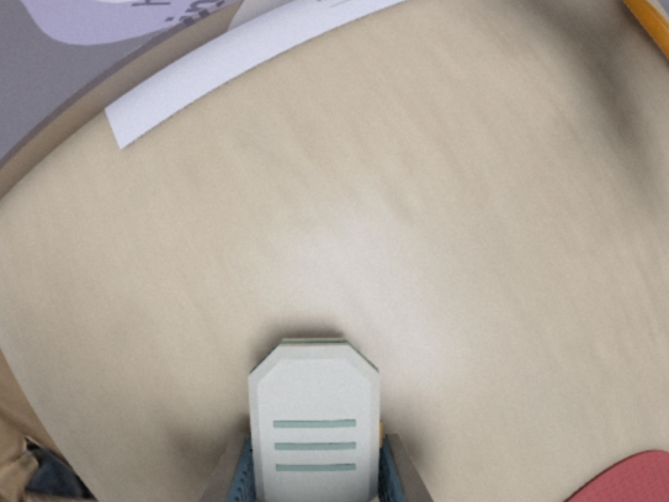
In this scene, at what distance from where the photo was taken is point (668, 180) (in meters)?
0.16

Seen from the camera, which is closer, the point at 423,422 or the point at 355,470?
the point at 355,470

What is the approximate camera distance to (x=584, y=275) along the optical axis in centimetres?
15.2

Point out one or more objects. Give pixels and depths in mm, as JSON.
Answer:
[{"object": "small white case", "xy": [301, 440], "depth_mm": 105}, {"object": "orange pen", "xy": [652, 16], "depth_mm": 154}]

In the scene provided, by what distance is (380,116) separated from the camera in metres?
0.15

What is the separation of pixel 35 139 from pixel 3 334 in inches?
4.18

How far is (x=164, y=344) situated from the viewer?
143 millimetres

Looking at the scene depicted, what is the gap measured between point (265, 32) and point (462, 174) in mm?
115

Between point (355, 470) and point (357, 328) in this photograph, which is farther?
point (357, 328)

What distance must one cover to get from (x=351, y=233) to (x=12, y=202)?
0.599ft

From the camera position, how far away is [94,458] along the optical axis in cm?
13.6

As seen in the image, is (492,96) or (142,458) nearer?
(142,458)

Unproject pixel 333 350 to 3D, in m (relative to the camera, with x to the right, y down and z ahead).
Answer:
(0.000, 0.031, 0.110)

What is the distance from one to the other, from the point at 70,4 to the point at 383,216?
0.663 ft

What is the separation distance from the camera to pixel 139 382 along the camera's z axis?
0.14m

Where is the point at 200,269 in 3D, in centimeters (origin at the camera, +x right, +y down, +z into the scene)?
(-5.6, 0.8, 14.7)

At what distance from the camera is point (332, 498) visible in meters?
0.10

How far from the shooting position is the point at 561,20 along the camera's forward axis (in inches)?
6.56
